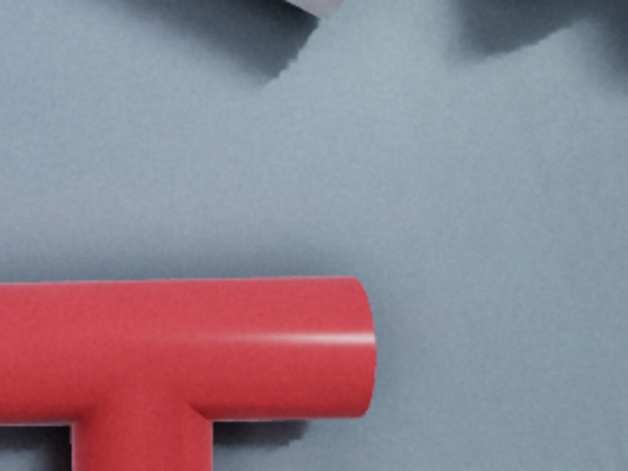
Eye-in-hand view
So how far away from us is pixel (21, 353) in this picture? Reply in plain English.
Close to 10.0 centimetres.
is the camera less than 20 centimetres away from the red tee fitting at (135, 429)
Yes
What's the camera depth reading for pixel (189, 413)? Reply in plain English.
10.8 centimetres, roughly.
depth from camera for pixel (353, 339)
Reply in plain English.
The depth is 11.2 centimetres.
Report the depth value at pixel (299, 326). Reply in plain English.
11.1 centimetres.
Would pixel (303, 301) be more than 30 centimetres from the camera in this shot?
No
